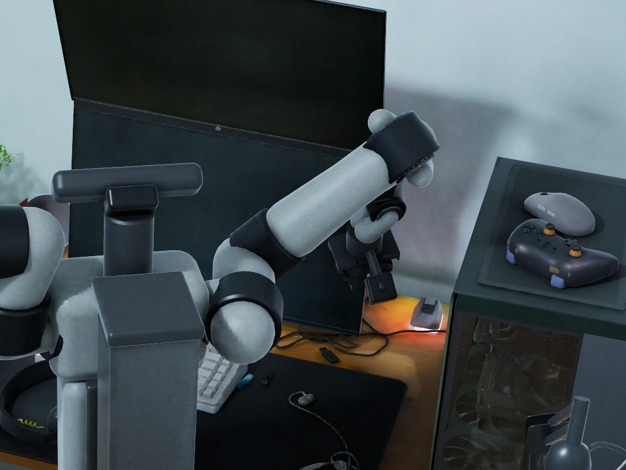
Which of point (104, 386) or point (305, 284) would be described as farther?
point (305, 284)

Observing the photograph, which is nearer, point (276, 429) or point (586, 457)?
point (586, 457)

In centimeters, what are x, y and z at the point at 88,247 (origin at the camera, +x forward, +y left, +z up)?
(259.4, 39.0, -2.2)

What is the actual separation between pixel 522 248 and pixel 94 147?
0.824 metres

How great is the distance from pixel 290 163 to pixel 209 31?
27.1cm

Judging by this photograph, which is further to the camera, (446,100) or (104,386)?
(446,100)

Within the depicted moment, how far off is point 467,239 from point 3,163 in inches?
35.86

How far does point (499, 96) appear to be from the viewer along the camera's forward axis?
255.4cm

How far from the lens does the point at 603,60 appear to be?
2.476 m

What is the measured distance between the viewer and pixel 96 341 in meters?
1.824

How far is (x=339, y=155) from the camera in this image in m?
2.410

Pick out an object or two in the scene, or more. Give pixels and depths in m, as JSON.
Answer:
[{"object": "dark blue game controller", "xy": [586, 266], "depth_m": 2.011}, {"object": "computer case", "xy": [612, 355], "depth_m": 1.983}, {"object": "black headphones", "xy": [22, 382], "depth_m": 2.341}, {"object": "computer mouse", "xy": [555, 207], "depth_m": 2.164}]

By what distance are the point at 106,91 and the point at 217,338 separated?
2.523 ft

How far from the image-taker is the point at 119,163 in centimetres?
251.7

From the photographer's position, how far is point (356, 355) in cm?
251.6

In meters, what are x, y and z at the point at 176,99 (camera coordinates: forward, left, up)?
(2.431, 0.221, 0.220)

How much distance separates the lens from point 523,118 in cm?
256.1

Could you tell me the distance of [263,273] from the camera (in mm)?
1923
